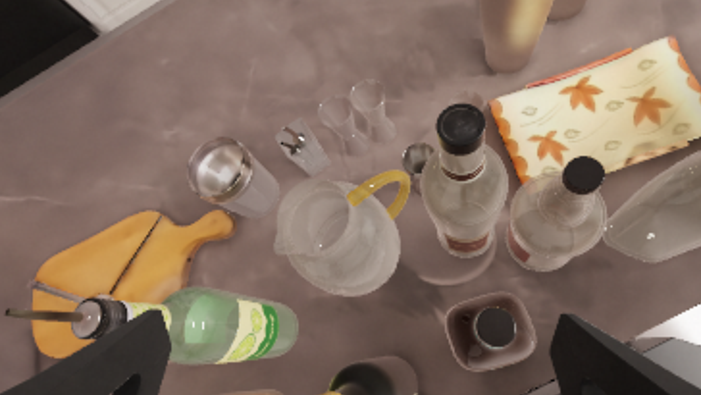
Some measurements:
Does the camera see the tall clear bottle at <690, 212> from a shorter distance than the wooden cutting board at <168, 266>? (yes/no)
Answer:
Yes.
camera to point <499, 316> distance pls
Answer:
31.3 centimeters.
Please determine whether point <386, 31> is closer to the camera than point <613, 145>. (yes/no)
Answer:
No.
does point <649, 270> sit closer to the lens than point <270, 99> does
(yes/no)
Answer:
Yes.
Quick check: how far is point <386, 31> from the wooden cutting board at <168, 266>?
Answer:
51.0 centimeters.
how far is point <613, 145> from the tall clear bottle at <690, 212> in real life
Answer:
20.8 centimeters.
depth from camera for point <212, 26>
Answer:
80.3 centimeters.
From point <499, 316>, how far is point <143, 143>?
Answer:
67.9 centimeters.
